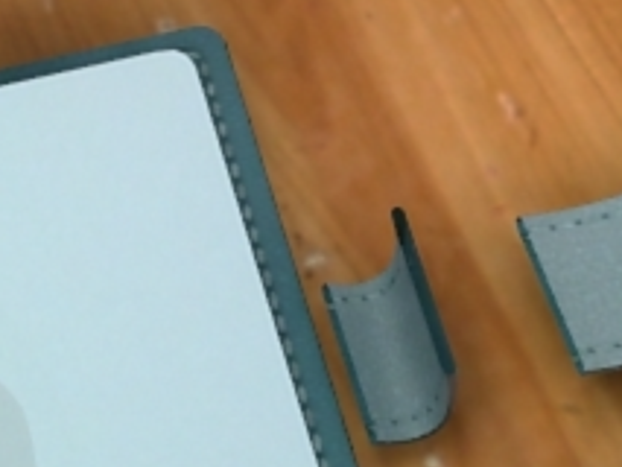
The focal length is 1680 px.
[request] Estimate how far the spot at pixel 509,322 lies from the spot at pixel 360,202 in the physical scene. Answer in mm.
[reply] ~24 millimetres
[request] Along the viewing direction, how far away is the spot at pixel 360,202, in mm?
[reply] ~209 millimetres
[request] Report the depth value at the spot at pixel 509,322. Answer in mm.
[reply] ~200 millimetres
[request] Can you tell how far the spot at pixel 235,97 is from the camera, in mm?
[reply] ~212 millimetres
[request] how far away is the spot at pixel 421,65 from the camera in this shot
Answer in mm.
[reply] ~219 millimetres
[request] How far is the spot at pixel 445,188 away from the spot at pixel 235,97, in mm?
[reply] ~28 millimetres
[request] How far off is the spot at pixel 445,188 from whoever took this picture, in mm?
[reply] ~210 millimetres
